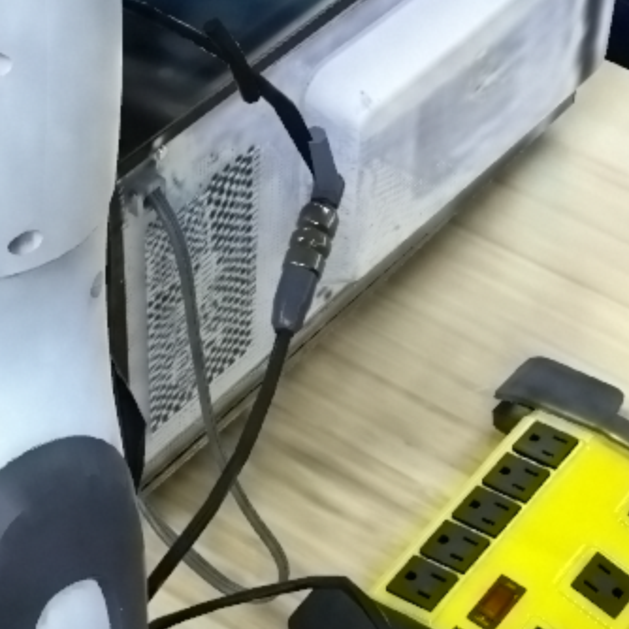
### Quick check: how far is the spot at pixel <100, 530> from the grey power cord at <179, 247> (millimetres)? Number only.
384

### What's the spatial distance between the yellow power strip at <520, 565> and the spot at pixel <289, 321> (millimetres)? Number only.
399

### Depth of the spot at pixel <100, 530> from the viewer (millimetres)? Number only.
528

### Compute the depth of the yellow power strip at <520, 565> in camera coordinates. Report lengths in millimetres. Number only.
1004

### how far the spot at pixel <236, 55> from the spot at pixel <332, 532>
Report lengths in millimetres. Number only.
498

